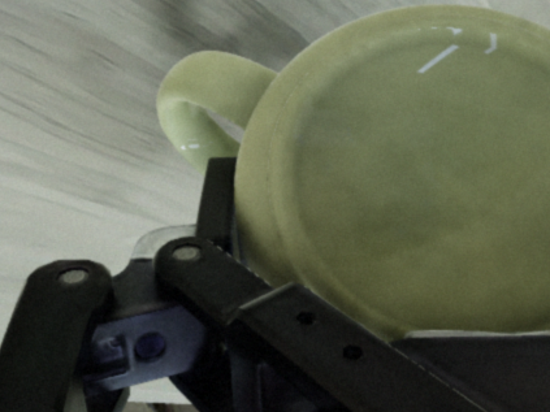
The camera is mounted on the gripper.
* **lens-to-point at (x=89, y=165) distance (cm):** 24.2
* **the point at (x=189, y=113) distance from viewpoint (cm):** 19.3
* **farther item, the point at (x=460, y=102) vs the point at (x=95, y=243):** point at (x=95, y=243)
